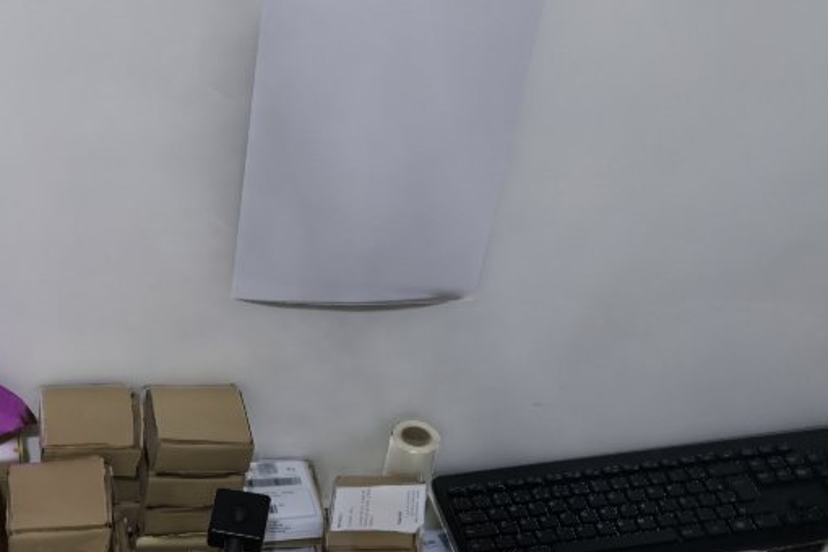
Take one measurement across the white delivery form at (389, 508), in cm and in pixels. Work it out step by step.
Actual size: about 7.8 cm
Endpoints: (334, 508), (424, 508)
Apparent size = 424 - 334 = 90 px
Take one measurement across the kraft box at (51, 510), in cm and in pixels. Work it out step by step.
Actual size: about 7.9 cm
Endpoints: (6, 513), (111, 508)
Apparent size = sqrt((111 - 6)^2 + (513 - 508)^2) = 105 px
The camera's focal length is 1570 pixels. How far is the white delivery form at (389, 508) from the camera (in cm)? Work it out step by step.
Distance = focal length * actual size / apparent size = 1570 * 7.8 / 90 = 136.1 cm
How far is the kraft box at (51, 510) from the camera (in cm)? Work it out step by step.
Distance = focal length * actual size / apparent size = 1570 * 7.9 / 105 = 118.1 cm
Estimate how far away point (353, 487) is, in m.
1.380
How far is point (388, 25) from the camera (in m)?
1.133
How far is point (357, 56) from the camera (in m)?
1.146
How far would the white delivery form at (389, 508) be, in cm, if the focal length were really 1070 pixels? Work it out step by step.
Distance = focal length * actual size / apparent size = 1070 * 7.8 / 90 = 92.7 cm
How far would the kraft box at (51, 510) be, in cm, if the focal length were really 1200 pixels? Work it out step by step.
Distance = focal length * actual size / apparent size = 1200 * 7.9 / 105 = 90.3 cm
